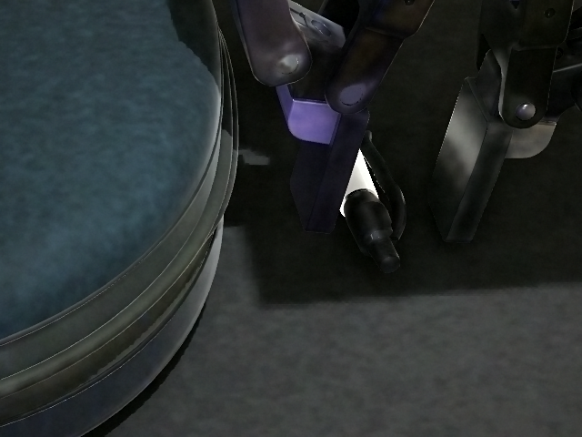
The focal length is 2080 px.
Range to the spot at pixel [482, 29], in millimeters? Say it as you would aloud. Five hundred eighteen millimetres.
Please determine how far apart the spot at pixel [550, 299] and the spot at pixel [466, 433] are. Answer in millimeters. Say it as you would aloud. Fifty-two millimetres.
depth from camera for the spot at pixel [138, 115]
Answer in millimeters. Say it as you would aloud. Four hundred seventy-nine millimetres.
